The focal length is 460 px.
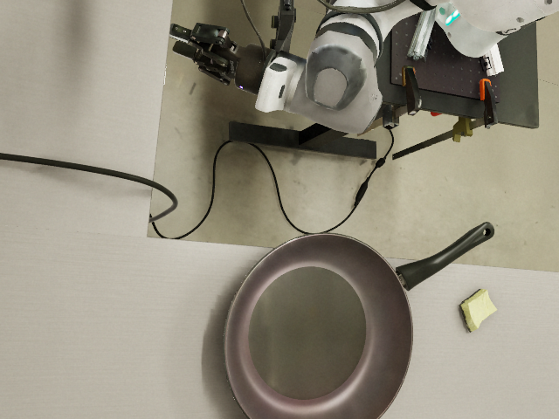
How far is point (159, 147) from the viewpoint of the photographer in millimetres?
1577

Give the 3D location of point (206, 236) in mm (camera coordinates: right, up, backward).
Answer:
(-256, -97, -1613)

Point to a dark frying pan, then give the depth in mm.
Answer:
[325,315], 736 mm

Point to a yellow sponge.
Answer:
[474, 316]

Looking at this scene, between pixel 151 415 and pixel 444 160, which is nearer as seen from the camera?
pixel 151 415

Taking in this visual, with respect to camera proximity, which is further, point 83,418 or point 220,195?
point 220,195

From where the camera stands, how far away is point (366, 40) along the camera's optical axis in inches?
24.79

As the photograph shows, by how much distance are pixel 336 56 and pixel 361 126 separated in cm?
13.6

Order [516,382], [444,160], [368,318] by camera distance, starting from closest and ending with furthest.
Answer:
[368,318], [516,382], [444,160]

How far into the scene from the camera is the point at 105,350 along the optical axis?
61.4cm

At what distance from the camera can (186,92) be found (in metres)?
1.631

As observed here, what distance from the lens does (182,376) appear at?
0.649 m

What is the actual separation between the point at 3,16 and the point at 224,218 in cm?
109.2

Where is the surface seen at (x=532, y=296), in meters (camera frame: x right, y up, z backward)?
(0.508, -0.174, -0.922)

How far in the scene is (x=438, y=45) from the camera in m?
1.034

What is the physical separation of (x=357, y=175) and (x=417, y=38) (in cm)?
91.7

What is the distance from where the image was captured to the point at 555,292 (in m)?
0.948

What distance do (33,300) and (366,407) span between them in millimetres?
506

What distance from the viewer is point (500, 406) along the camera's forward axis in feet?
2.840
